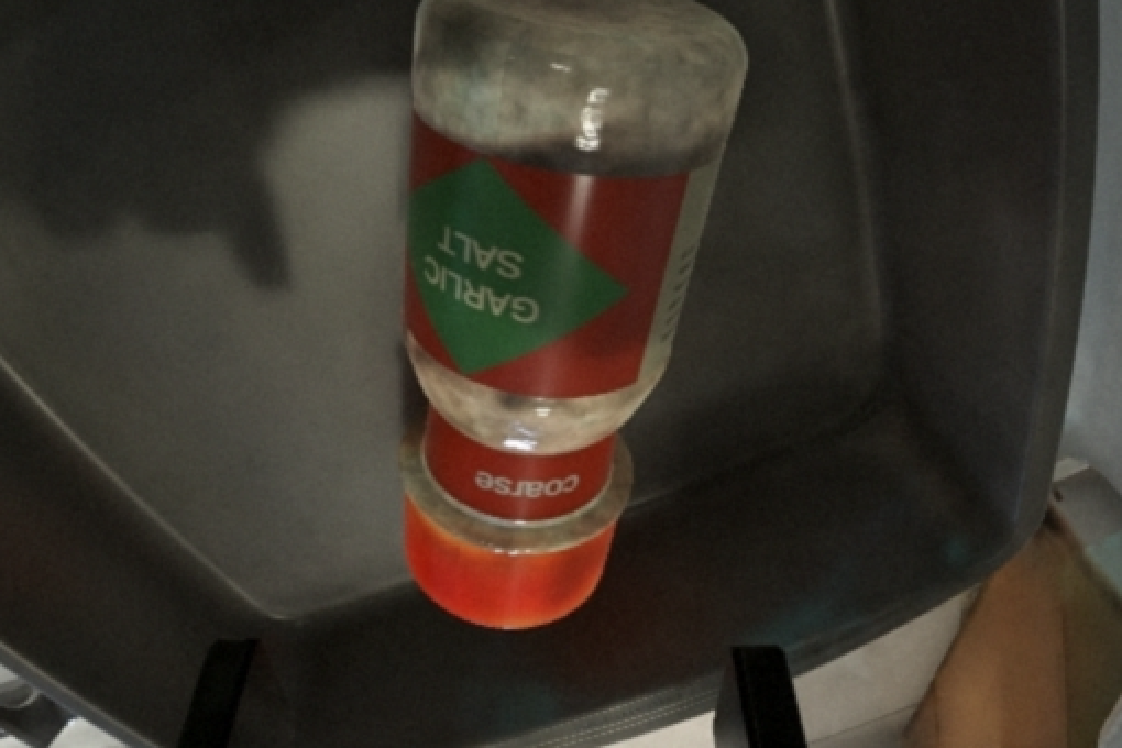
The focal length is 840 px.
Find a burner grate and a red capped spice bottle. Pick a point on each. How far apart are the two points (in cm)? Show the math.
Burner grate: at (40, 716), depth: about 27.0 cm
Red capped spice bottle: at (621, 139), depth: about 9.3 cm
Gap in the image plane: about 25.6 cm
Depth gap = 27.0 - 9.3 = 17.7 cm
Distance = sqrt(gap in the image plane^2 + depth gap^2) = sqrt(25.6^2 + 17.7^2) = 31.1 cm
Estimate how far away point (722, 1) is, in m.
0.12
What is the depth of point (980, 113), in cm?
11.3
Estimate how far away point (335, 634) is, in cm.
21.7
